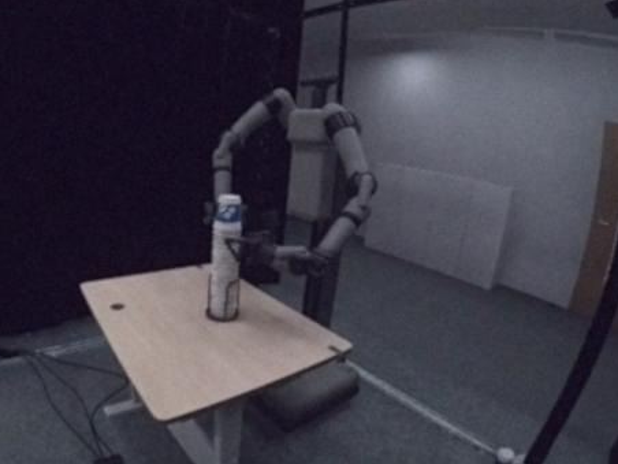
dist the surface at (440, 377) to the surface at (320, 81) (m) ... 1.72
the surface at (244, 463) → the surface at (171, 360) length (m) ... 0.70
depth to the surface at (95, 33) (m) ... 1.63
